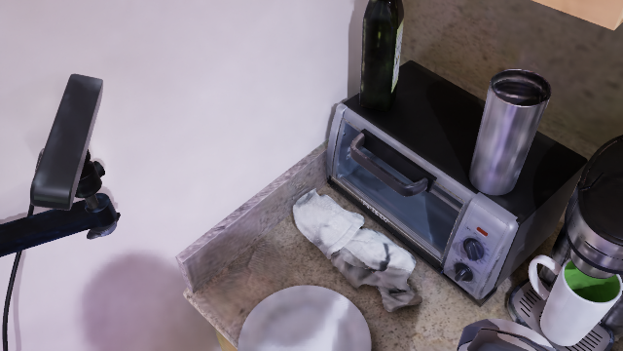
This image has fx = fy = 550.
Query: does the white mug near (588, 298) sit further than 40 cm away from the lens
A) No
B) Yes
Result: B
Query: does the silver steel tumbler near (502, 118) sit further than 48 cm away from the lens
A) No
B) Yes
Result: B
Query: does the dark bottle near (376, 89) sit further than 50 cm away from the lens
A) No
B) Yes
Result: B
